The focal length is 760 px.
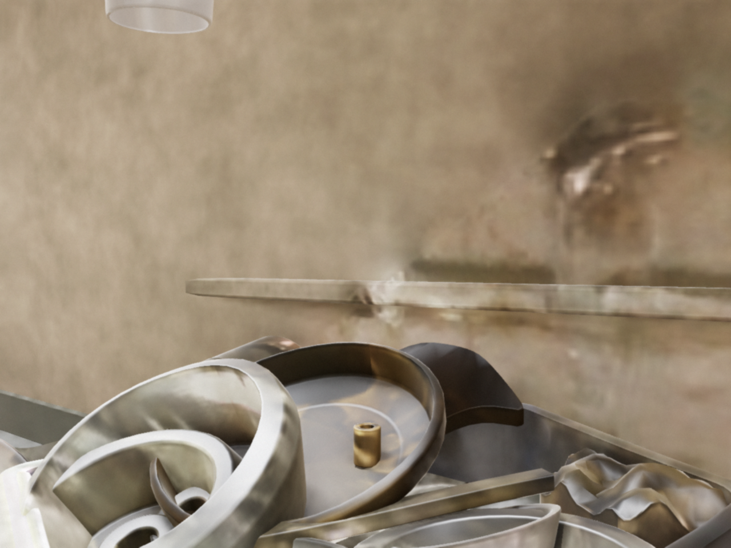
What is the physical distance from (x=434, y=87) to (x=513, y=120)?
59 mm

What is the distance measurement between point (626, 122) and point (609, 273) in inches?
3.11

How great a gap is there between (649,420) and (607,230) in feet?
0.33

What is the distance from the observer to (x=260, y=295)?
563mm

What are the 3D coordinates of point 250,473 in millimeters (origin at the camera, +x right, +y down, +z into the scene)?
(-34, 58, 222)

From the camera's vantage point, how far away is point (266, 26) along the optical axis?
547mm

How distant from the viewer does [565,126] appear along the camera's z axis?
414 millimetres

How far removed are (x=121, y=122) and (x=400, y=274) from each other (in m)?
0.32

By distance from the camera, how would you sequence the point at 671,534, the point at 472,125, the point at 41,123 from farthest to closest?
1. the point at 41,123
2. the point at 472,125
3. the point at 671,534

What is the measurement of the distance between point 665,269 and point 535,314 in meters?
0.08

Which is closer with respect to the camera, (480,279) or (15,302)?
(480,279)

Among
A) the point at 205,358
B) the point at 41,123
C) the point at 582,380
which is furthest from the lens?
the point at 41,123

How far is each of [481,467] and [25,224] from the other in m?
0.59

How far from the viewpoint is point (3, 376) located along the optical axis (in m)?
0.83

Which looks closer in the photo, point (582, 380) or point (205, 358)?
point (582, 380)

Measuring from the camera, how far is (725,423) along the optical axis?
0.37 metres

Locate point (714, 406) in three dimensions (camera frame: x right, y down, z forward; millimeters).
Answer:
(172, 65, 375)

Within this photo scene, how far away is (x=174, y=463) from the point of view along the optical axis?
0.27 metres

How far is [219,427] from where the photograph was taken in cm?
29.1

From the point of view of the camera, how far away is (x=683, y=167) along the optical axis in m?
0.38

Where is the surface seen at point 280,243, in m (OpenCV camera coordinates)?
(-0.062, -0.022, 0.553)

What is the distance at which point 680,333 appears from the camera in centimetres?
38.3
